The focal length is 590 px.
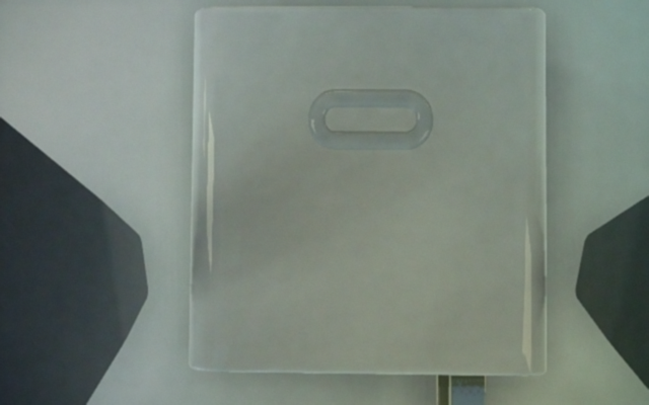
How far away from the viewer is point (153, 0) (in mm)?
125

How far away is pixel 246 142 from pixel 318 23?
2.3 cm

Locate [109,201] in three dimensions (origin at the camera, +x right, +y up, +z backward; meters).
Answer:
(-0.045, 0.000, -0.124)

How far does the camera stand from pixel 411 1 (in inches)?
4.89

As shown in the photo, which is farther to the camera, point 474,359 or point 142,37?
point 142,37

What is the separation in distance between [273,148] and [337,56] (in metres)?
0.018

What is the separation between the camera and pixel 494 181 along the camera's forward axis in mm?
95

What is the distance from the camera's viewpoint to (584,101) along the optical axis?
12.3cm

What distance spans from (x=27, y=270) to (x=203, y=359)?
0.038 metres

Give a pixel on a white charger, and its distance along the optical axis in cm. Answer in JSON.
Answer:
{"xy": [316, 259], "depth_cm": 9.5}

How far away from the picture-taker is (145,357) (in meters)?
0.123

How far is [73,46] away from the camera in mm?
125

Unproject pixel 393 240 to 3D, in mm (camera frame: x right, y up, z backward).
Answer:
(11, -6, -95)

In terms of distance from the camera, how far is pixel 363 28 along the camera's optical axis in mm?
96

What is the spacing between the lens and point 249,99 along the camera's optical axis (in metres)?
0.096

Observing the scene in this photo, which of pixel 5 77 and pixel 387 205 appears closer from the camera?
pixel 387 205

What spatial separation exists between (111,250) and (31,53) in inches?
2.52

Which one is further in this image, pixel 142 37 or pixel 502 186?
pixel 142 37
